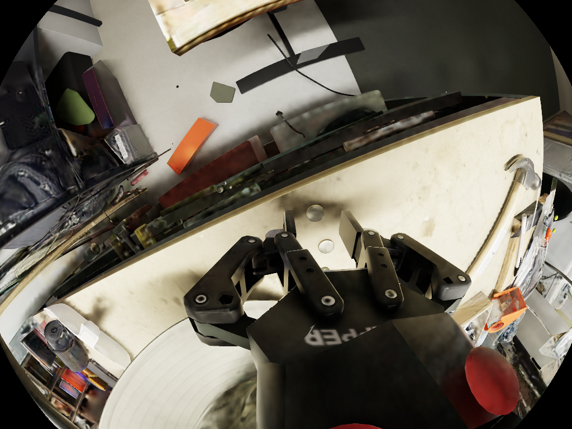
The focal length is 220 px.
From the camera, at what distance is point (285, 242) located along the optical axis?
0.12 metres

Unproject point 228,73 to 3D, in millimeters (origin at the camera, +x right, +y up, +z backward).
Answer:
(-279, 688, -873)

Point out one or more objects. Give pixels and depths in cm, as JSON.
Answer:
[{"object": "dark cylinder", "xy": [78, 344], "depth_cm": 30.0}, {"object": "orange case", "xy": [187, 148], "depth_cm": 94.0}, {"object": "hammer", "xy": [525, 178], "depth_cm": 15.5}]

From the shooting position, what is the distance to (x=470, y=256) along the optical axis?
225 mm

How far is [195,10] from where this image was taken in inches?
7.25

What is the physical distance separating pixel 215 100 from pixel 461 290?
1108 millimetres

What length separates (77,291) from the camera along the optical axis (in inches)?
9.53

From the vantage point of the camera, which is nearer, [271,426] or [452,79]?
[271,426]

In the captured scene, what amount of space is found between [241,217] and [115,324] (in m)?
0.34

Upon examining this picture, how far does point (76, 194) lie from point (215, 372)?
2.328ft

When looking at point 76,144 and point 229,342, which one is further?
point 76,144

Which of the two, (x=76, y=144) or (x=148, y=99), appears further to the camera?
(x=148, y=99)

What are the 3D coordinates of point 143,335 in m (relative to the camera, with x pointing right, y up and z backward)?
(-0.242, -0.206, -0.271)

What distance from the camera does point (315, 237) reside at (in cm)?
19.8

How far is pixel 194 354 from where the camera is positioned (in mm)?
148

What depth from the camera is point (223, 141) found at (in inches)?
40.18

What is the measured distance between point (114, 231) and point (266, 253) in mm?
415

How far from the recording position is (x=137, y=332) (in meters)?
0.27
